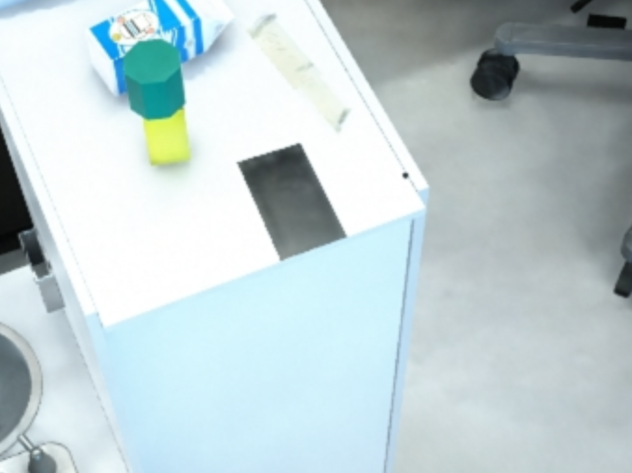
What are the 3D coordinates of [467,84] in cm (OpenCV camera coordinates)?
(22.0, -22.3, 206.0)

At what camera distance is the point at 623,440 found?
176.0 centimetres

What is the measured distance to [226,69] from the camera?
3.365 feet

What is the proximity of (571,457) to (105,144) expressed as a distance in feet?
3.136

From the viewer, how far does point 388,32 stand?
2.114 m

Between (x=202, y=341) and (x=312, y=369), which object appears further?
(x=312, y=369)

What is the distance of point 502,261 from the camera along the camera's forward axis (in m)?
1.899

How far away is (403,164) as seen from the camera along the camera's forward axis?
3.205ft

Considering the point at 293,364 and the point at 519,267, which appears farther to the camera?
the point at 519,267

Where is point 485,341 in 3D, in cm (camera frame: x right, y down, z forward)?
(22.2, 13.9, 183.3)

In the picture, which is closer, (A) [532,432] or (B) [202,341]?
(B) [202,341]

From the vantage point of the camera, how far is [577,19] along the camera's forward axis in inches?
83.63

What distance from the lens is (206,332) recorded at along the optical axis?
3.316 ft

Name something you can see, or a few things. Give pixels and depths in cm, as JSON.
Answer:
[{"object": "yellow block", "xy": [170, 144], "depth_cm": 96.2}, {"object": "green octagonal block", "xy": [144, 64], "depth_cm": 90.2}]

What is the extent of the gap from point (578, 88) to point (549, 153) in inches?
5.00

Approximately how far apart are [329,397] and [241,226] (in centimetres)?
29.5

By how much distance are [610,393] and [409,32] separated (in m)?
0.647

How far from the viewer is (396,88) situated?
6.748 feet
